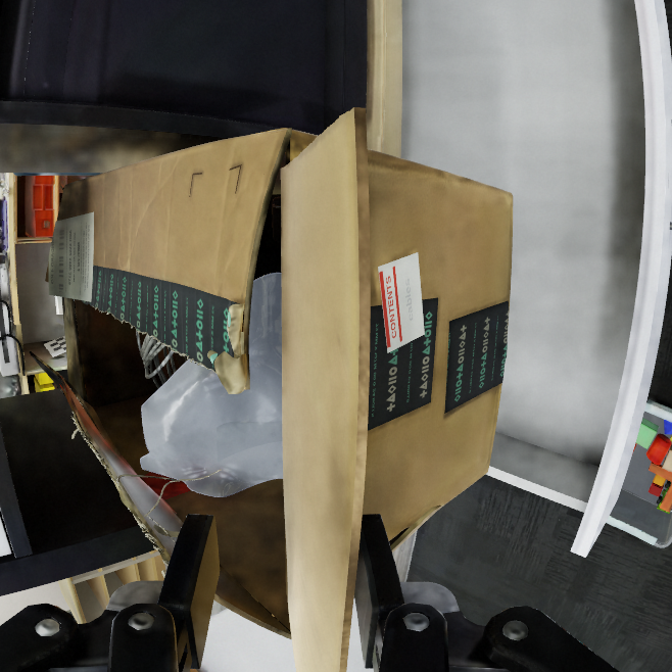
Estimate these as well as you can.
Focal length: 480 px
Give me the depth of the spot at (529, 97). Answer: 48.7 cm.
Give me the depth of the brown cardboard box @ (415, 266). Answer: 26.0 cm.
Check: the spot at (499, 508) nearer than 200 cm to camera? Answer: Yes.
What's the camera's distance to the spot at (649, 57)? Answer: 29.8 cm.
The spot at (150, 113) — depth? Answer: 31.2 cm.
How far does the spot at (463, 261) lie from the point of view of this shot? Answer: 29.9 cm.
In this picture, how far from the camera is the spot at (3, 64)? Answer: 23.5 cm.
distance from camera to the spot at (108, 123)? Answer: 29.1 cm.
